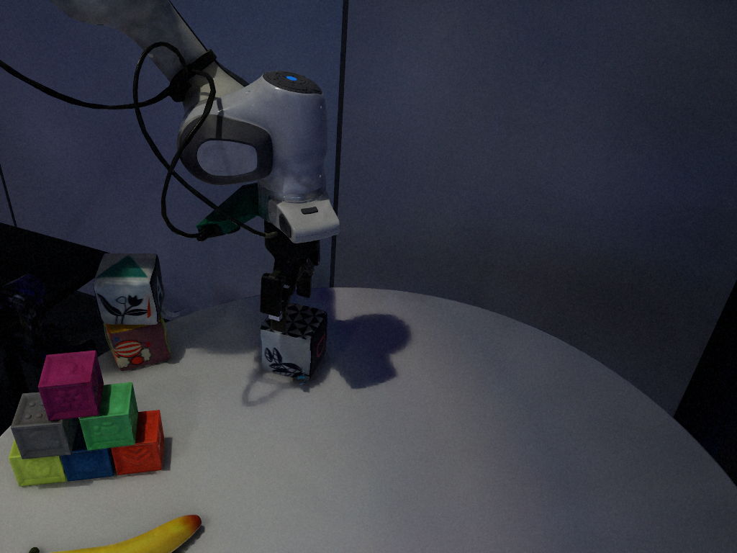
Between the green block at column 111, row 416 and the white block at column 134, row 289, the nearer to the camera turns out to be the green block.
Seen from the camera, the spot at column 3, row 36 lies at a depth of 184.5 centimetres.
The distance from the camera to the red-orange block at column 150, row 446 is 78.5 centimetres.
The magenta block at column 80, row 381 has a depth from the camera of 70.5 centimetres.
